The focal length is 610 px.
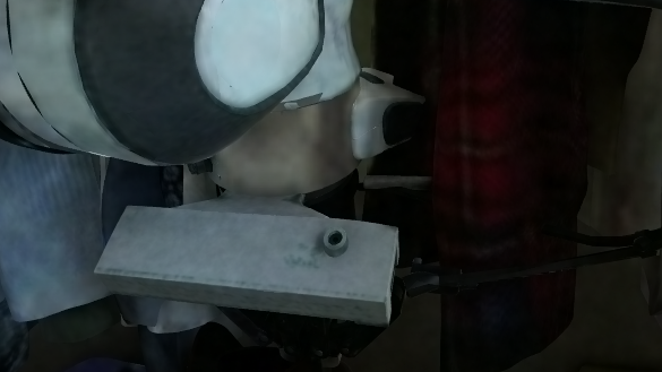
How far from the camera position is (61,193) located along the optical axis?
0.424 metres

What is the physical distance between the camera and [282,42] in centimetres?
21.5

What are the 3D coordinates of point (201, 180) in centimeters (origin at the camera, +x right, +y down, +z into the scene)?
(-7.9, -0.3, 37.8)

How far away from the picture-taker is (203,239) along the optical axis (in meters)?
0.274

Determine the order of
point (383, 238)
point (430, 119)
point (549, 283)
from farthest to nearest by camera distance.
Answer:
point (430, 119), point (549, 283), point (383, 238)

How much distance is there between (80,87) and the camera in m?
0.177

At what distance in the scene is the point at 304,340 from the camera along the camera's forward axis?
410 mm

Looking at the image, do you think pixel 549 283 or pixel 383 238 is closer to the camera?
pixel 383 238

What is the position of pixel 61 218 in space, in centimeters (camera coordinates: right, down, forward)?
(-18.5, 2.3, 42.8)

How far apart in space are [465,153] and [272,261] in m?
0.095

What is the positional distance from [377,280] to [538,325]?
83 mm

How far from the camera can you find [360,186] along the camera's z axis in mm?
338

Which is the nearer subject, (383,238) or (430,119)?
(383,238)

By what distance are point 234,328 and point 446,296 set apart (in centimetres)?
31.5

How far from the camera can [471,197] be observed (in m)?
0.260

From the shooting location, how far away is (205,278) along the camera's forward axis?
0.855 ft

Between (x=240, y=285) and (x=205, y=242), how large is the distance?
1.17 inches

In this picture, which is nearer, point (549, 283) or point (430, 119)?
point (549, 283)

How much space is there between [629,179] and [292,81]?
10.80 inches

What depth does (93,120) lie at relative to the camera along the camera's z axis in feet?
0.604

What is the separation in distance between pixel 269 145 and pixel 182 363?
25.2cm

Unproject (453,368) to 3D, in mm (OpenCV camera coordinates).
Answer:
(55, 82, 270)

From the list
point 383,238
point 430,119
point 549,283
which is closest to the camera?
point 383,238
